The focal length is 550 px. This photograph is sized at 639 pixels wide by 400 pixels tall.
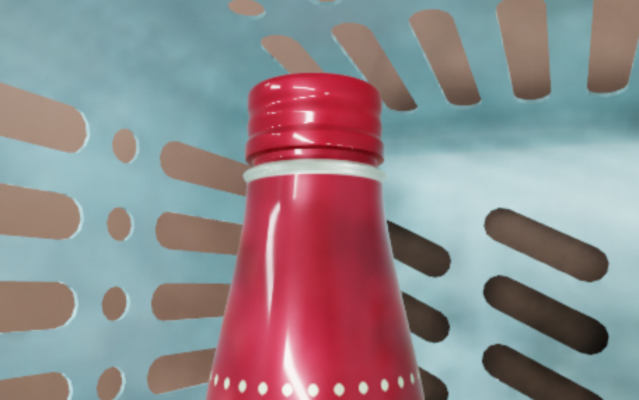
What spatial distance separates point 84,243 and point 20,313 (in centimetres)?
17.3

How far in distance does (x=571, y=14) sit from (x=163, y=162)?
173mm

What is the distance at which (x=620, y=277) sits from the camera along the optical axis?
160 mm

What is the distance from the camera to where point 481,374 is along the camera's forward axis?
0.172 m

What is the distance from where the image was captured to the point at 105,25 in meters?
0.121

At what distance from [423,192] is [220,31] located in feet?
0.288

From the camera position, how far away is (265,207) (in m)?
0.116

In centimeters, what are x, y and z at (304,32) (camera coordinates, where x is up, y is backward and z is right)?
(3.9, -13.5, -0.3)

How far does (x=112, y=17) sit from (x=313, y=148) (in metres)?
0.050

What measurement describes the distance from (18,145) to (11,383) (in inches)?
7.78

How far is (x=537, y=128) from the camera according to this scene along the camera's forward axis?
174 mm

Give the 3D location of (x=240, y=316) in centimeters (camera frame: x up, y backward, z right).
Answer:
(-2.4, -11.2, -1.6)

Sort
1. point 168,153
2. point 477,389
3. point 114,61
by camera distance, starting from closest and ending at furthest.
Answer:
point 114,61 → point 477,389 → point 168,153

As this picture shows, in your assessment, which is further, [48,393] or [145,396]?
[48,393]

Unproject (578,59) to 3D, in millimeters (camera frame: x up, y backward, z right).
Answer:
(34, -137, 63)

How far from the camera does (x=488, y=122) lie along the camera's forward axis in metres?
0.178

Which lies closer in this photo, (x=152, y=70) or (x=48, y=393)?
(x=152, y=70)

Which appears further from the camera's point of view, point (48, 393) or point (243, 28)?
point (48, 393)

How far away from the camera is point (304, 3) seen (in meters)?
0.124

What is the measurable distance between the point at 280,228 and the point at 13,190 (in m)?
0.219

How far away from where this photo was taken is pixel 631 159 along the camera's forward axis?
0.537 ft

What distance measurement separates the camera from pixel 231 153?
17.1cm

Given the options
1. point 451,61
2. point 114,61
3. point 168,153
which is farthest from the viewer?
point 168,153
